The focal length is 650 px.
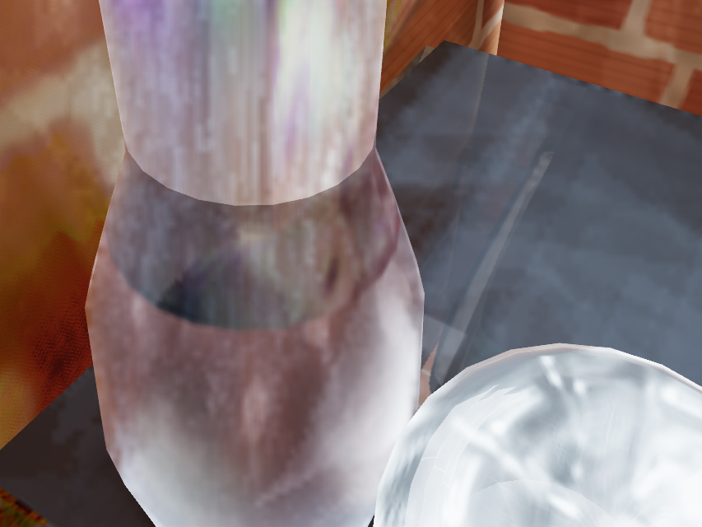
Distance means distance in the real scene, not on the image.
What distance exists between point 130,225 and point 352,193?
4.6 centimetres

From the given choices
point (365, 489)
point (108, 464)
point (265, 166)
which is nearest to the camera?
point (265, 166)

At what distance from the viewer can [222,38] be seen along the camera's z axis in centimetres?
9.5

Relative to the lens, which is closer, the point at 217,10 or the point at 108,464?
the point at 217,10

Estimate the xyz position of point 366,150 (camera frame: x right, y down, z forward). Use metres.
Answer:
(0.003, -0.022, 0.129)

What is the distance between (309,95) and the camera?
105 millimetres

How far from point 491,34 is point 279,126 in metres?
0.826

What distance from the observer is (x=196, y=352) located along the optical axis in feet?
0.449

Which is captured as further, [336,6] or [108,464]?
[108,464]

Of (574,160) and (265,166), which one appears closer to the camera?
(265,166)

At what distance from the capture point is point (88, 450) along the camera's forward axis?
0.912 feet

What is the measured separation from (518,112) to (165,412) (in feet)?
1.055

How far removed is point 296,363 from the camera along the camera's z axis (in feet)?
0.458

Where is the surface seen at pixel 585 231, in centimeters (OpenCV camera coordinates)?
(12.4, -1.7, 34.3)

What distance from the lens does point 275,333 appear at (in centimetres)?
13.4

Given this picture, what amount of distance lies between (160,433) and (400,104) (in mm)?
304

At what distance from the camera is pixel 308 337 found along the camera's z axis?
0.138m

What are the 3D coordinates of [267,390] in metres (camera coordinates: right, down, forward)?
(-0.018, 0.028, 0.141)

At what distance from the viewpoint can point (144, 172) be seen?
123 mm

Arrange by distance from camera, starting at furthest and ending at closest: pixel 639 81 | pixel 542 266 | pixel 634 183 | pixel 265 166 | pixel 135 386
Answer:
pixel 639 81 > pixel 634 183 > pixel 542 266 > pixel 135 386 > pixel 265 166

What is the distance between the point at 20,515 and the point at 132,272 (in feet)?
0.597

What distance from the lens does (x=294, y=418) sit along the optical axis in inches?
5.76
